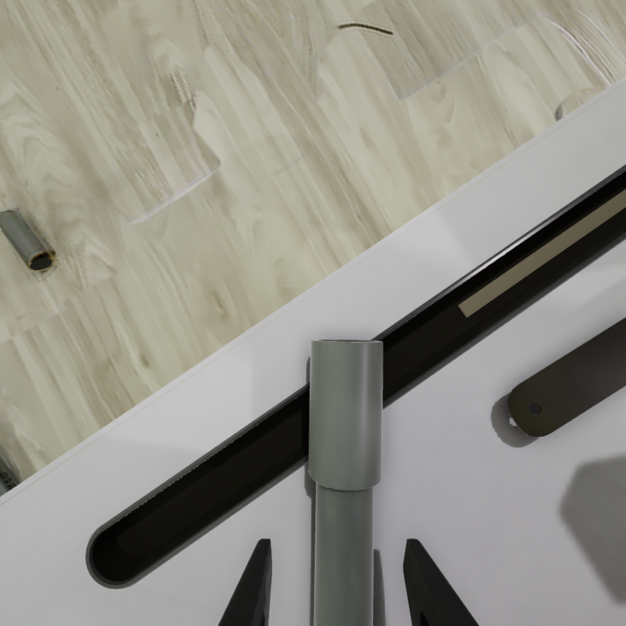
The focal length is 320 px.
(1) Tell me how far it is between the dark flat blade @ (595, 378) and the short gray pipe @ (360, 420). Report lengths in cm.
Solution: The distance is about 9.3 centimetres.
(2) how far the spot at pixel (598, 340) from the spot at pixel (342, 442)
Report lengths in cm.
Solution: Around 10.5 centimetres.
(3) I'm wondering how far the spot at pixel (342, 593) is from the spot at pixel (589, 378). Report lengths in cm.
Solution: Best guess: 11.7 centimetres.
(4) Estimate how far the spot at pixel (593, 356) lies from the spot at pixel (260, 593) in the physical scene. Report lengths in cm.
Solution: It comes to 13.6 centimetres.
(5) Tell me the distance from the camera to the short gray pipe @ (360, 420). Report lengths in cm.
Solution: 10.4 centimetres from the camera.
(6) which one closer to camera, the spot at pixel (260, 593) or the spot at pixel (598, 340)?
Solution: Looks like the spot at pixel (260, 593).
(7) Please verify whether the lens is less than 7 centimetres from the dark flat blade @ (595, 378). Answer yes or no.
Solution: no
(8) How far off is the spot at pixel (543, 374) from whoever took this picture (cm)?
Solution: It's 12.0 centimetres away.
